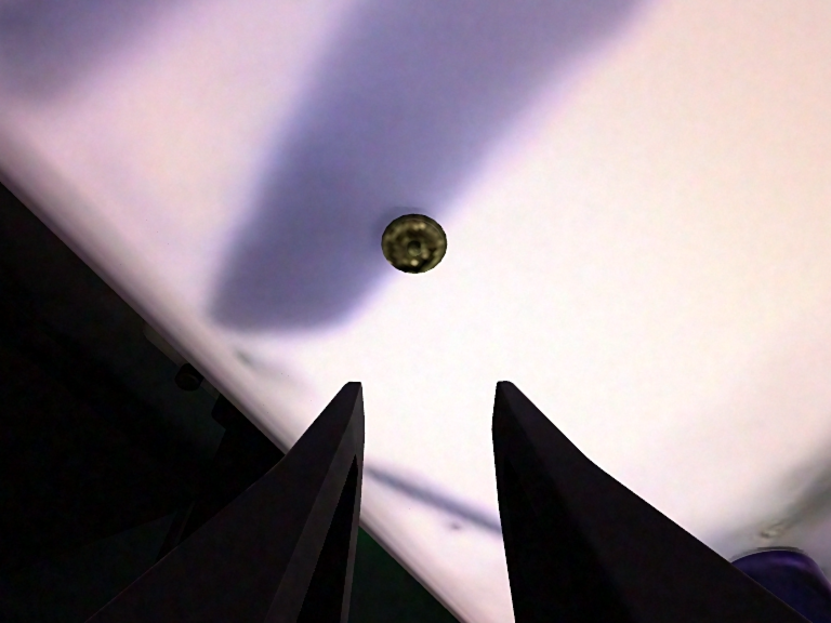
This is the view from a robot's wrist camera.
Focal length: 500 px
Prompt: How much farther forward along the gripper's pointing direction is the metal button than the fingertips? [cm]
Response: 4.9 cm

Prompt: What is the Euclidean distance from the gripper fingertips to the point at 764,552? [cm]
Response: 22.6 cm

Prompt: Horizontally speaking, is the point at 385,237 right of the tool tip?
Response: no

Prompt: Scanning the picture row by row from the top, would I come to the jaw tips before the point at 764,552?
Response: yes

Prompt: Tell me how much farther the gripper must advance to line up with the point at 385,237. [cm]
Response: 5.2 cm

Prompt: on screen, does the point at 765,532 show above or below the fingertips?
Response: below

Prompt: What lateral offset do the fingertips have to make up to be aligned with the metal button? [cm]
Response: 0.5 cm left

